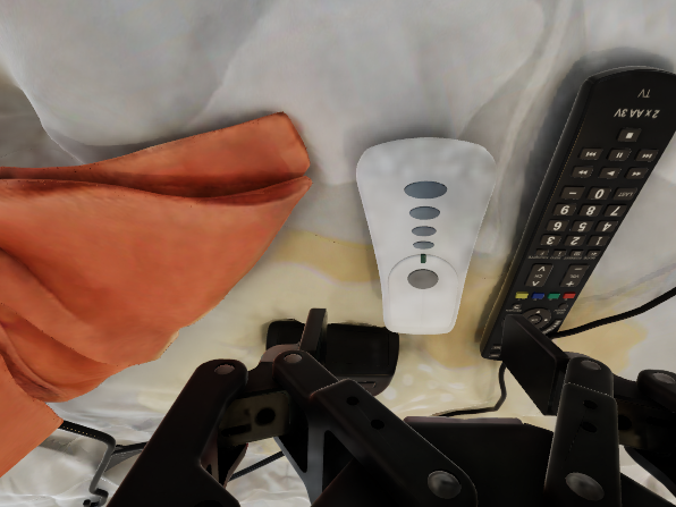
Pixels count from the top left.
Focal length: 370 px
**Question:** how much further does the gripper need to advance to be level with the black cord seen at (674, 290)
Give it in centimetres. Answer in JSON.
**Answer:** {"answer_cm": 7.0}

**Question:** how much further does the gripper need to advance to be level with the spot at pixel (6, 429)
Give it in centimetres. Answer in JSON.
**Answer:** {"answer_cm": 4.7}

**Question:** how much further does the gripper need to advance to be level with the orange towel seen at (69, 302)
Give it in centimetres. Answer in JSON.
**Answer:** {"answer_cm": 3.5}

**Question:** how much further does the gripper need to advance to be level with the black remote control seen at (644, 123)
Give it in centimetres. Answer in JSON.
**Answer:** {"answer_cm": 2.1}

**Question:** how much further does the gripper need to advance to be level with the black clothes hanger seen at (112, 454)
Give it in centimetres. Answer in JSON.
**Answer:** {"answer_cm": 15.6}

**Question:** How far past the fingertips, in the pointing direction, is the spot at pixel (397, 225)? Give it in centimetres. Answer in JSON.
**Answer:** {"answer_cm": 1.1}

